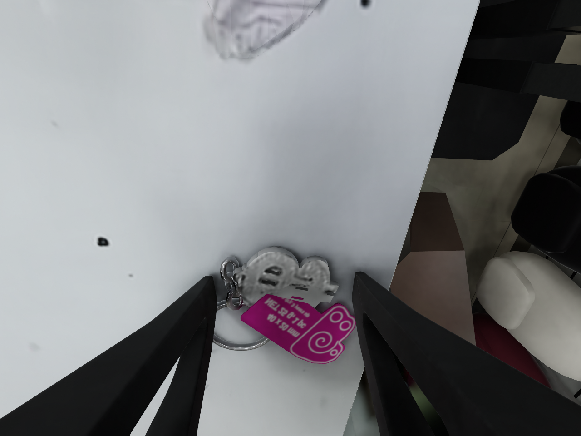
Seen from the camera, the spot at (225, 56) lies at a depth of seventy-three millimetres.
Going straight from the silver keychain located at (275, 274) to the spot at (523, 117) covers one thousand one hundred four millimetres.
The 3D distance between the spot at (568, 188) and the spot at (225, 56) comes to one thousand one hundred ninety-six millimetres.
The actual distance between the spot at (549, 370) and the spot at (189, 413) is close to one thousand six hundred thirty-nine millimetres.
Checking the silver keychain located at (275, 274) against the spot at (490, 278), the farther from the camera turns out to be the spot at (490, 278).
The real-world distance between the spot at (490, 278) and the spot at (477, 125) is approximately six hundred fifty-one millimetres.
